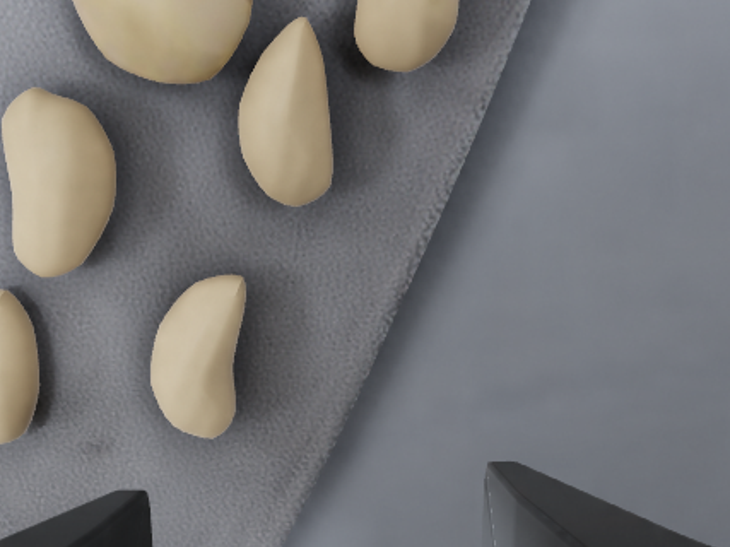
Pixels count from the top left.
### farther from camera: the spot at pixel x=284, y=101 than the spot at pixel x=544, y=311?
No.

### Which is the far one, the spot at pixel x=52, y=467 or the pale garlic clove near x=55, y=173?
The spot at pixel x=52, y=467.

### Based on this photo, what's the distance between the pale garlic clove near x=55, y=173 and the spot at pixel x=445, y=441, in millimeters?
92 millimetres.

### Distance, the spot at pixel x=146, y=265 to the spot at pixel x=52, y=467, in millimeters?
48 millimetres.

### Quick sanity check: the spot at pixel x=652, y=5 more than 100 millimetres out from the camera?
Yes.

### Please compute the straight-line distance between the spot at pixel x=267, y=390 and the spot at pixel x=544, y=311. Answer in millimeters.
55 millimetres.

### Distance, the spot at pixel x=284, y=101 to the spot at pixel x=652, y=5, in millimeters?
69 millimetres.

